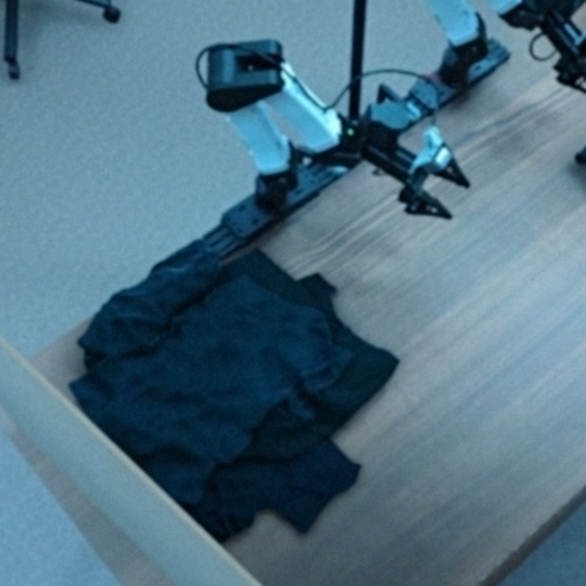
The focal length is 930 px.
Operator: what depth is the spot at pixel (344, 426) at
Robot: approximately 5.4 ft
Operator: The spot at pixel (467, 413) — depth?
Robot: approximately 5.5 ft
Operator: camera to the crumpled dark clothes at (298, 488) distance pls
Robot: approximately 5.2 ft
